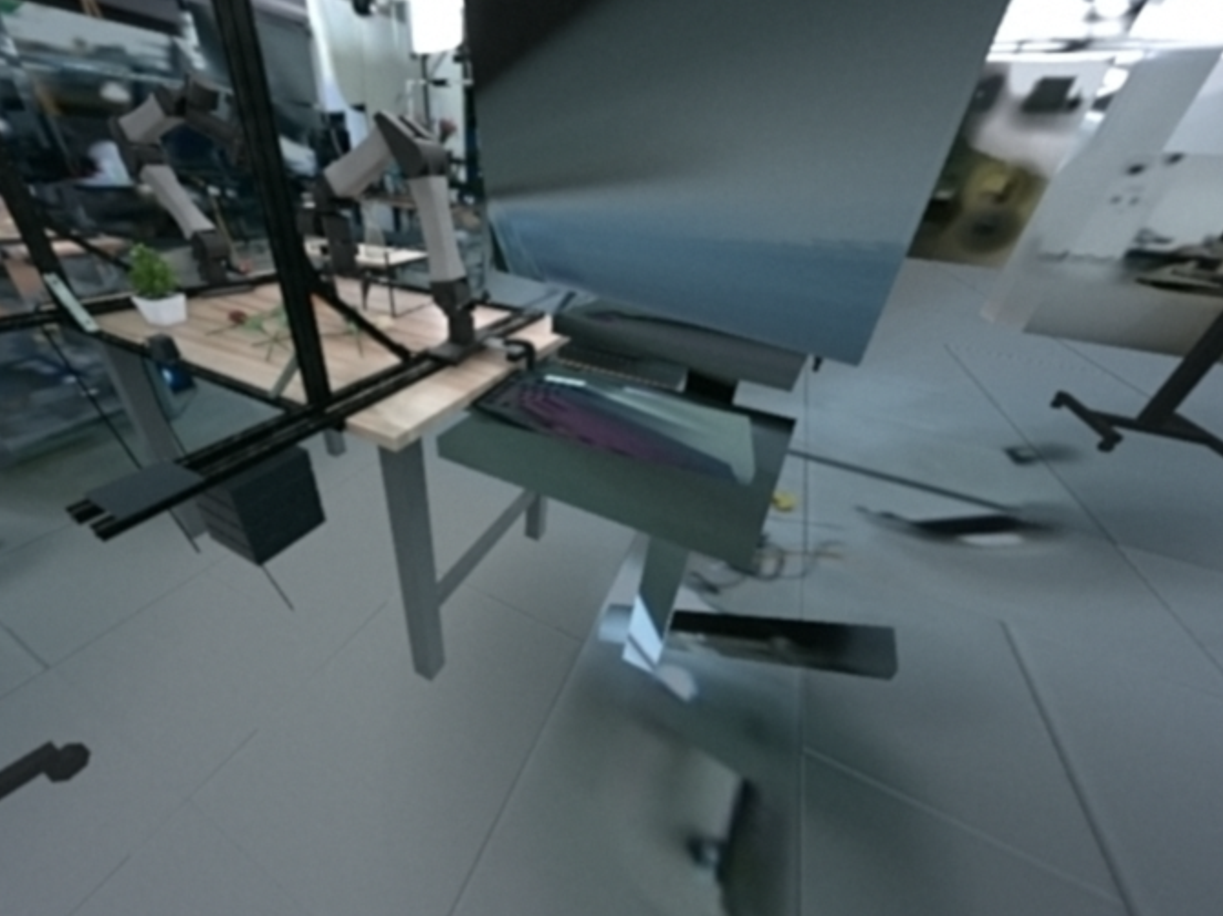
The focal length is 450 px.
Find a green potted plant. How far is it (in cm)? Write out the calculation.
Pixel: (145, 283)
Endpoints: (143, 248), (165, 324)
Size in pixels = sqrt((165 - 143)**2 + (324 - 248)**2) = 79 px
Actual size ~ 18.2 cm
Depth = focal length * actual size / size in pixels = 450 * 18.2 / 79 = 103.7 cm
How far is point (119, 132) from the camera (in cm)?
118.8
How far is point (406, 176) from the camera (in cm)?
87.3
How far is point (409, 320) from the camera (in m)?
1.272
